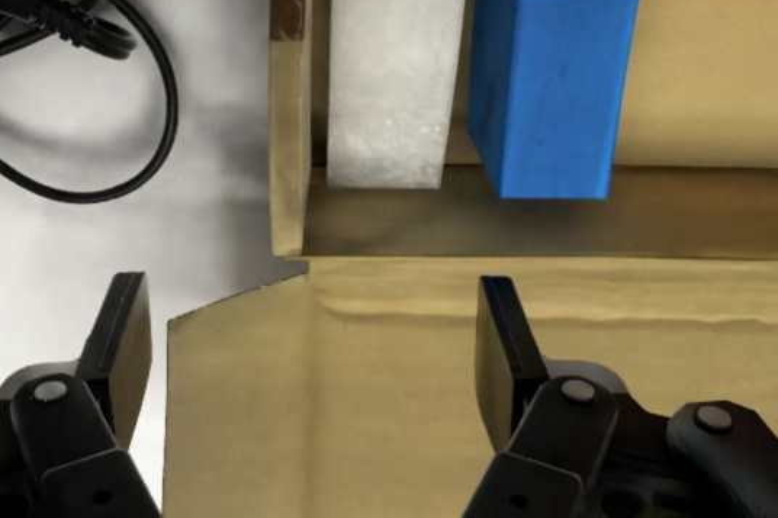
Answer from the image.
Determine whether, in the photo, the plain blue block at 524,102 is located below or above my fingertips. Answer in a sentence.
In the photo, the plain blue block at 524,102 is above the fingertips.
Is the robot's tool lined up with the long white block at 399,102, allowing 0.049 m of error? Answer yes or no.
Yes
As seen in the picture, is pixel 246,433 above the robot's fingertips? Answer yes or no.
No.
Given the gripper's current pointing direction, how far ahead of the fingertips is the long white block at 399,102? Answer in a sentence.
Counting only the direction the gripper points, the long white block at 399,102 is ahead of the jaw tips by 0.074 m.
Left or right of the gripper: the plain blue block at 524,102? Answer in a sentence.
Relative to my fingers, the plain blue block at 524,102 is on my right.
